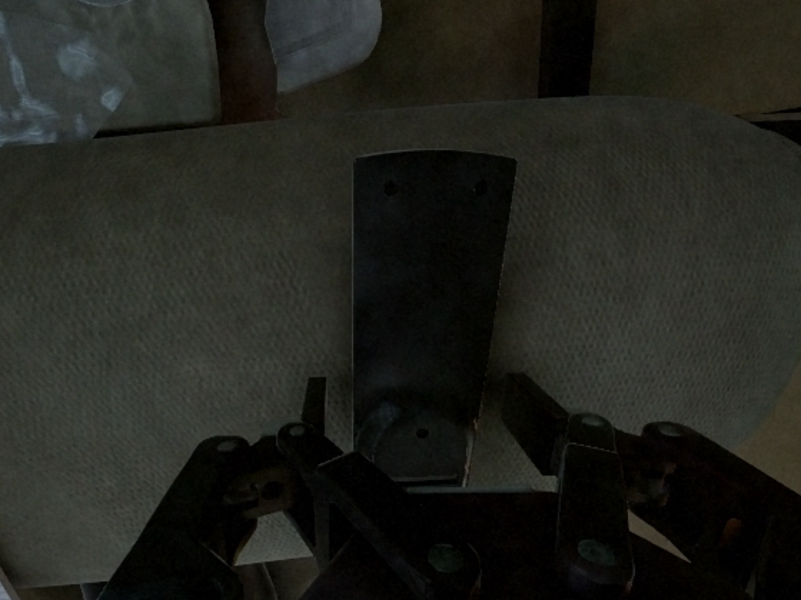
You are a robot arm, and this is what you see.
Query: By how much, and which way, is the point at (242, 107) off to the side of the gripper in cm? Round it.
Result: Approximately 12 centimeters left.
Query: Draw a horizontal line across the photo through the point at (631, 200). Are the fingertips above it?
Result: No.
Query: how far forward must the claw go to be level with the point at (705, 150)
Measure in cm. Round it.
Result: 3 centimeters or so.
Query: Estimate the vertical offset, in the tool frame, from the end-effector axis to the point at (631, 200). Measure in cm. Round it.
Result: Estimate: 7 centimeters up.
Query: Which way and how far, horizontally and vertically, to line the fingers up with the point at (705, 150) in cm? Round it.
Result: Slide 12 centimeters right and 9 centimeters up.
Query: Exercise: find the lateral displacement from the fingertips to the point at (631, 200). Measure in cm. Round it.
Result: Best guess: 9 centimeters right.
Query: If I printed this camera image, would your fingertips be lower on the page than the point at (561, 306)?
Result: Yes.
